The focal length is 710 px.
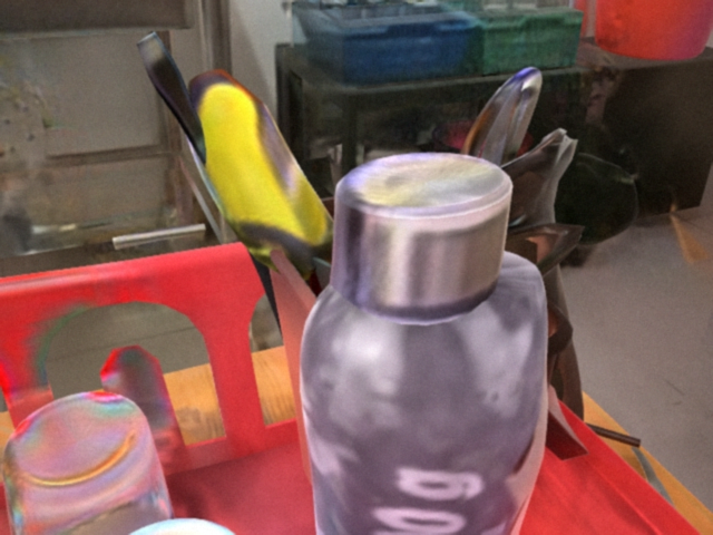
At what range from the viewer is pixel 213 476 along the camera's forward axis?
0.38 meters

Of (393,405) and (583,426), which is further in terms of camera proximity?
(583,426)

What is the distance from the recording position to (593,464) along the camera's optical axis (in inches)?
9.60

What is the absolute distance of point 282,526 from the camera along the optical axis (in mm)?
350

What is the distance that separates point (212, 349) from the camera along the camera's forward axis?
367mm

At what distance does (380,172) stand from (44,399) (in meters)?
0.25

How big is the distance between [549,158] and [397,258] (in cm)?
12.3

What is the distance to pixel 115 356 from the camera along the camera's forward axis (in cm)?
35.2

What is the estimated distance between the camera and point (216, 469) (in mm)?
382

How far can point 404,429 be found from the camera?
0.556 ft

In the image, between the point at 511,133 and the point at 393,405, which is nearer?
the point at 393,405

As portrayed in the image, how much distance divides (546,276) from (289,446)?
193 millimetres

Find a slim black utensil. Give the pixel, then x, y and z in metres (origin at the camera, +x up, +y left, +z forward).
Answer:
(164, 61), at (0.081, 0.076, 0.279)

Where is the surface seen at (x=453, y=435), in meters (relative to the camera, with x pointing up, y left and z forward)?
(-0.040, -0.023, 0.170)

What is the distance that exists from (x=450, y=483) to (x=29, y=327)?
0.24 meters

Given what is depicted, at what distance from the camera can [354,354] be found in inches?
6.74

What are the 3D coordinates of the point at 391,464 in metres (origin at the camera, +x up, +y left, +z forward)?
(-0.048, -0.009, 0.173)

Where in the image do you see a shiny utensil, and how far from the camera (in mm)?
(507,113), 245 mm

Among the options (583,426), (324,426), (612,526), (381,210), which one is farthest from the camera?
(583,426)
